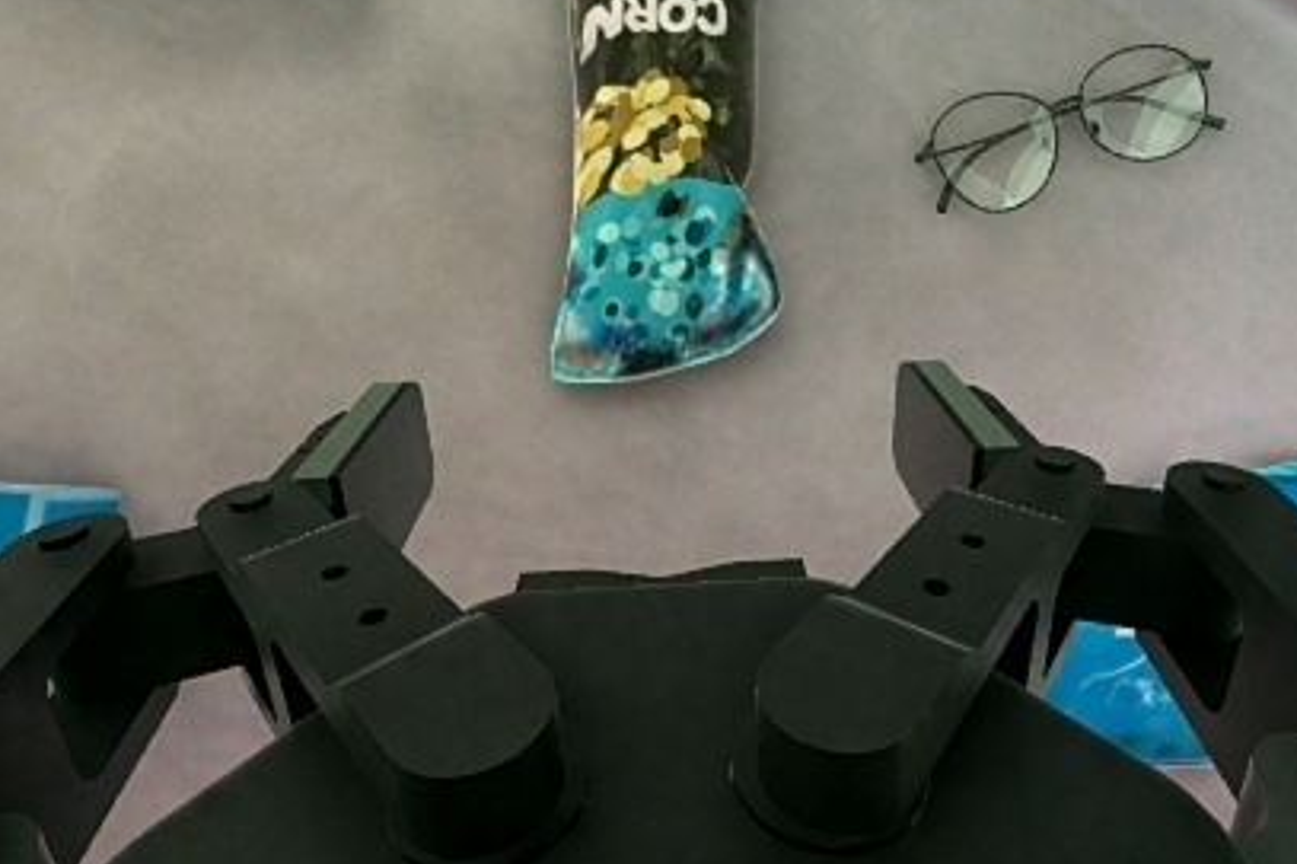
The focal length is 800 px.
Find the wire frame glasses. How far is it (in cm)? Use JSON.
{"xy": [1145, 100], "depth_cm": 34.0}
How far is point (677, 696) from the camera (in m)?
0.069
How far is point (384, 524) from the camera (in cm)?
12.1
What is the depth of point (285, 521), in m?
0.094
